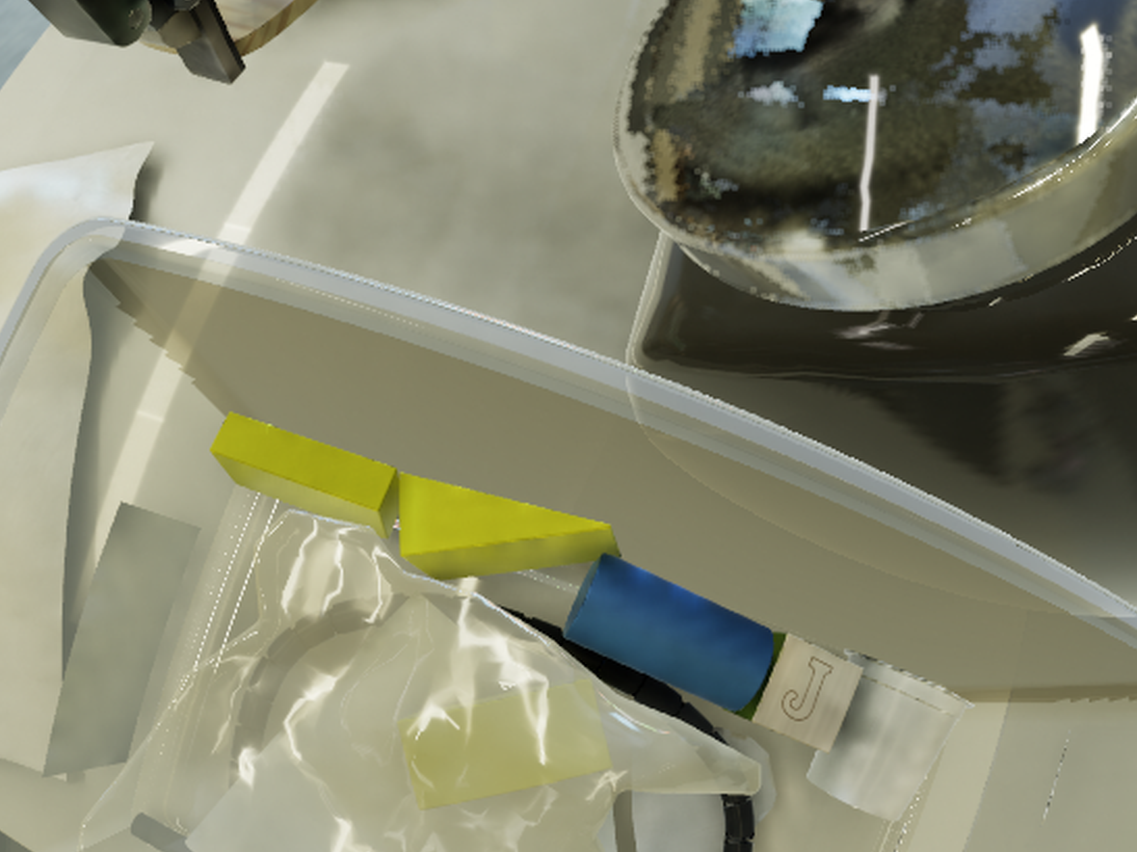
Q1. How wide is the blue round block at (x=641, y=636) from the gripper's point of view? No need to be exact.
A1. 0.03 metres

Q2. What does the blue round block at (x=641, y=636) measure lengthwise? No need to be exact.
A2. 0.06 metres

Q3. How far is the flat yellow block at (x=277, y=464) from where the picture was taken? No need to be exact.
A3. 0.19 metres

